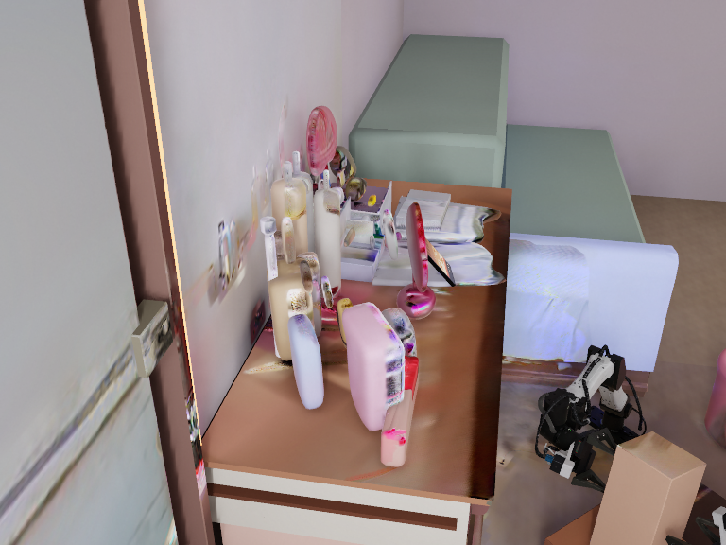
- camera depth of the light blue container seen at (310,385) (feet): 4.5
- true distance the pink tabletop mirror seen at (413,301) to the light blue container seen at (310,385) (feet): 1.3
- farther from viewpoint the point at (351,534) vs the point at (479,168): point at (479,168)
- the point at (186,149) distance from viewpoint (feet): 3.9
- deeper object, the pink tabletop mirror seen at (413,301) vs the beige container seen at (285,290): pink tabletop mirror
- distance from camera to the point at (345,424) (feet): 4.5
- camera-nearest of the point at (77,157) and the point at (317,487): point at (77,157)
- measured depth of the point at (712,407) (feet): 7.5
